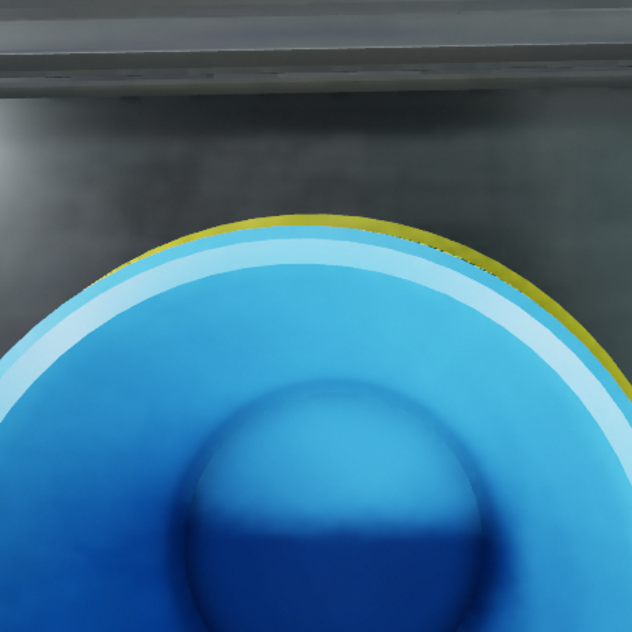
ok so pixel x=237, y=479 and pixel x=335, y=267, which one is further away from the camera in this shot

Pixel x=237, y=479.

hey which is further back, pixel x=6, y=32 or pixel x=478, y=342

Pixel x=6, y=32.

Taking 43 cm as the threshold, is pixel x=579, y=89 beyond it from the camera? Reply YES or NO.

NO.

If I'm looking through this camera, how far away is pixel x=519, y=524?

13.1 cm.

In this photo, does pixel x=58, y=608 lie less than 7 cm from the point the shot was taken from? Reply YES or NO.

NO.

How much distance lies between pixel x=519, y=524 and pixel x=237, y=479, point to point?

5.0 cm.

